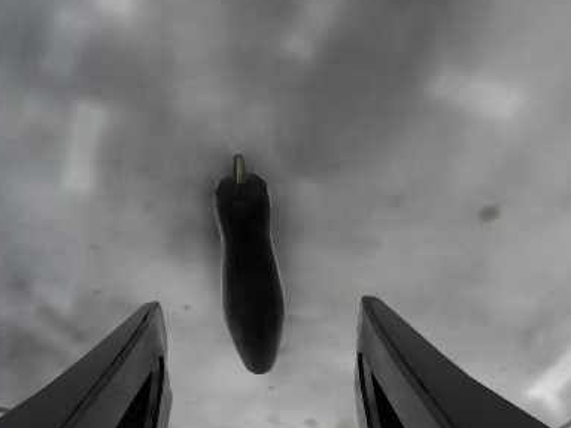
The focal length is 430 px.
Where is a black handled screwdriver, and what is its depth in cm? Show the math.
Pixel: (245, 282)
Endpoints: (222, 265), (277, 261)
Apparent size = sqrt((277 - 222)**2 + (265 - 261)**2) = 55 px
Actual size ~ 1.8 cm
Depth = focal length * actual size / apparent size = 430 * 1.8 / 55 = 14.1 cm
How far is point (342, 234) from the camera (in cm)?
15.5
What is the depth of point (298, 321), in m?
0.185
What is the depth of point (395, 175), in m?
0.140
